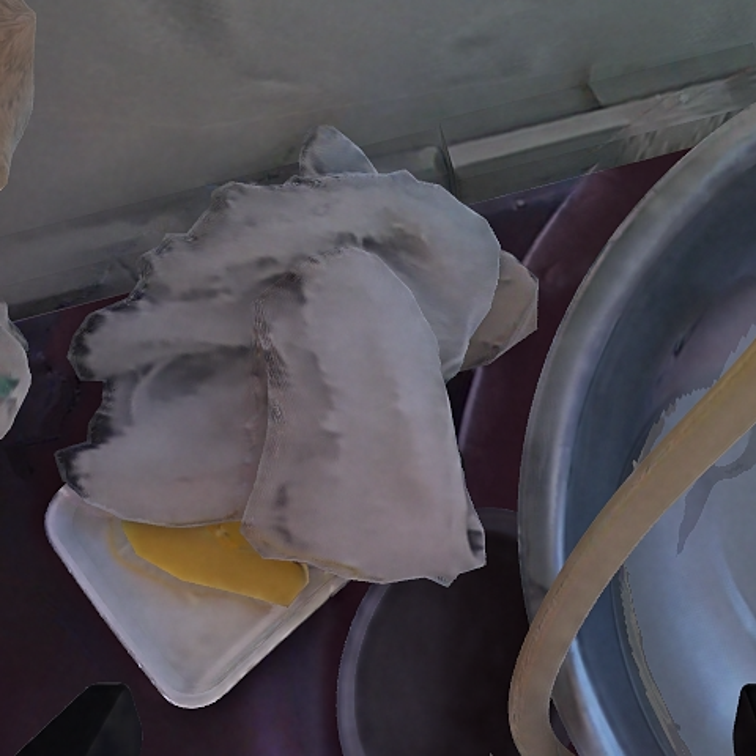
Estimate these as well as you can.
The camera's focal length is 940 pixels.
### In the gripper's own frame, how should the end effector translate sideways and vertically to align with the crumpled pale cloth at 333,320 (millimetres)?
57 mm left / 75 mm down

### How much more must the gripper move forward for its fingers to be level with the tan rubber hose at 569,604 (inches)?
5.9 in

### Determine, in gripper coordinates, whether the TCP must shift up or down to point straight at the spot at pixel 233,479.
Down

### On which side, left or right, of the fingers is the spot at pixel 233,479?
Left

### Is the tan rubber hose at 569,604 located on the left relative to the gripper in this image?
No

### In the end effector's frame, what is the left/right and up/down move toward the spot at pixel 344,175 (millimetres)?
58 mm left / 38 mm down

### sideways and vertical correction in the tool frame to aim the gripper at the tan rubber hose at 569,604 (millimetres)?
30 mm right / 133 mm down

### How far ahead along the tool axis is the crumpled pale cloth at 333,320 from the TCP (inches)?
9.5 in

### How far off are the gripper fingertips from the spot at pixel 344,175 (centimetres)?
30.8 cm

